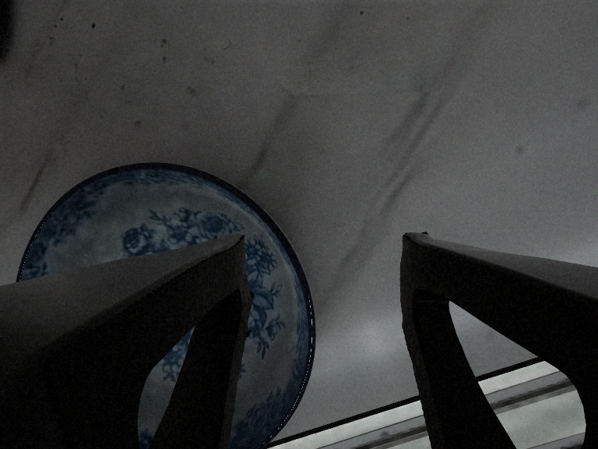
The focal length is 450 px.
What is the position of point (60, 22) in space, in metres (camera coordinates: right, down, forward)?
(-0.114, -0.096, 0.213)

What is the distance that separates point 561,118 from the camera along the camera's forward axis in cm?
18.2

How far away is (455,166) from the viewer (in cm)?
19.1

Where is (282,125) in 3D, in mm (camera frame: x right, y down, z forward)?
(-8, -45, 201)

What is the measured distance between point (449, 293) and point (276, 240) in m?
0.090

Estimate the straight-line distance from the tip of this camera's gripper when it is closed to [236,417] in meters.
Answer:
0.108

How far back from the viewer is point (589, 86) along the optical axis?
0.179 metres

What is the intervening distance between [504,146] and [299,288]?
0.352 ft

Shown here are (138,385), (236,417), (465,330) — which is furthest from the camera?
(465,330)

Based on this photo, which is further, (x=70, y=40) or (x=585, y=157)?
(x=70, y=40)

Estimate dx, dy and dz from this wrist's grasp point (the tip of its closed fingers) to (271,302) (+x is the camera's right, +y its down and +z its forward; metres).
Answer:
(-0.017, 0.025, 0.094)

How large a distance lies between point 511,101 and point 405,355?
119 millimetres

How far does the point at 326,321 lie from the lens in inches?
8.21

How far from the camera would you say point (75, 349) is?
1.07 inches

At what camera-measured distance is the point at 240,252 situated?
3.34 inches

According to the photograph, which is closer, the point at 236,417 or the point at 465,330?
the point at 236,417

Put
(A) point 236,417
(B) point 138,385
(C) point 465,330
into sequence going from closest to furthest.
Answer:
(B) point 138,385
(A) point 236,417
(C) point 465,330

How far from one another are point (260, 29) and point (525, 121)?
4.72 inches

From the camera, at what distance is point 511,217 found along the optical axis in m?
0.190

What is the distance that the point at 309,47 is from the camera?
195mm

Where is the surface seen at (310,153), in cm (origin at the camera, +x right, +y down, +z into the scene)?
(0.5, -3.2, 20.0)

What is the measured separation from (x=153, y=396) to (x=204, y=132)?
11.9 centimetres

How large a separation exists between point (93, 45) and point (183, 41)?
1.79 inches

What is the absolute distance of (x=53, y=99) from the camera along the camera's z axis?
21.8 cm

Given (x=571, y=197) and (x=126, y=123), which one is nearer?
(x=571, y=197)

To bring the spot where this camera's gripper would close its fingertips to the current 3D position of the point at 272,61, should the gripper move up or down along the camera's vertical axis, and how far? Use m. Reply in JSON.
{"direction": "up", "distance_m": 0.080}

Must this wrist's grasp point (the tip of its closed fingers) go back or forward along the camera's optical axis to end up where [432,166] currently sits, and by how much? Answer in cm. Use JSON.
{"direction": "forward", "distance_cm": 9.6}
